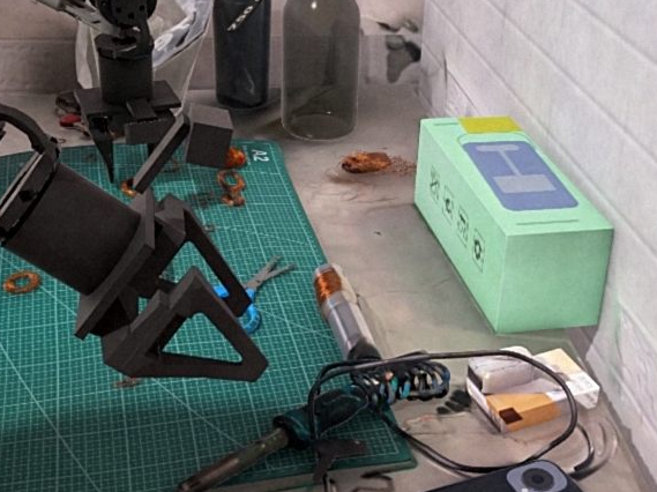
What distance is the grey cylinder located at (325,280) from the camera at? roughly 40 inches
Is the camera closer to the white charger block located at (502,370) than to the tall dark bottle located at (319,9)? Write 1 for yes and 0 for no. 1
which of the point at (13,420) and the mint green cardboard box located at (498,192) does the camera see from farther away the mint green cardboard box located at (498,192)
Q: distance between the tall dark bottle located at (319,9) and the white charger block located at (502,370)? roughly 24 inches
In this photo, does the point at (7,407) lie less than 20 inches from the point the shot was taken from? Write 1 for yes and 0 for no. 0
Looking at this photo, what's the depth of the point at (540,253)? roughly 38 inches
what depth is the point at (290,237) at roughly 45 inches
